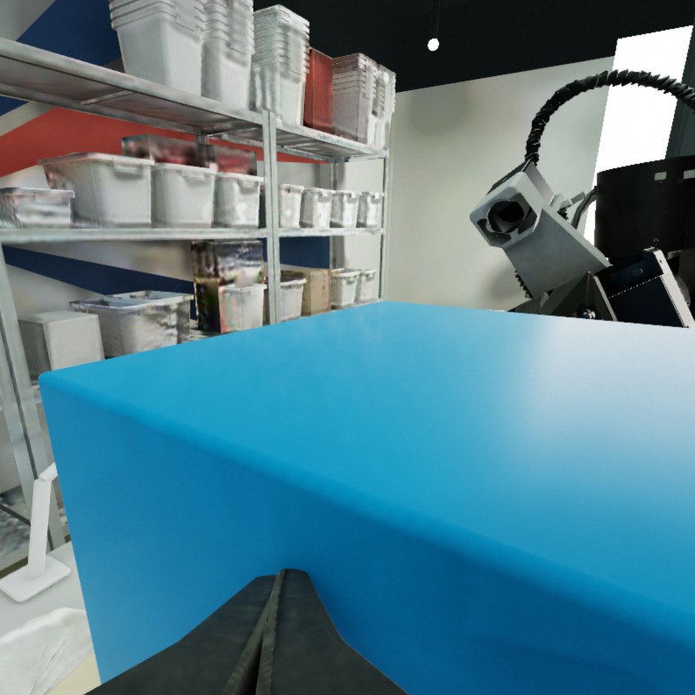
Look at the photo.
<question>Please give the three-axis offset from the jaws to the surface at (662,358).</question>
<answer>right by 11.7 cm, then up by 3.3 cm, then forward by 7.6 cm</answer>
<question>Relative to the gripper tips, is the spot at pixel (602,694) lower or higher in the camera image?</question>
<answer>lower</answer>
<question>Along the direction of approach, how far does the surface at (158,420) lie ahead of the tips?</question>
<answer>approximately 2.7 cm</answer>
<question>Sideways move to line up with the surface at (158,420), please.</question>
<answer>left by 2.9 cm</answer>
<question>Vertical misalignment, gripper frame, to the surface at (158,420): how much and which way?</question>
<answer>up by 2.7 cm</answer>
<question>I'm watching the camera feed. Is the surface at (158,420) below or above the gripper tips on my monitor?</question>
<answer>above</answer>
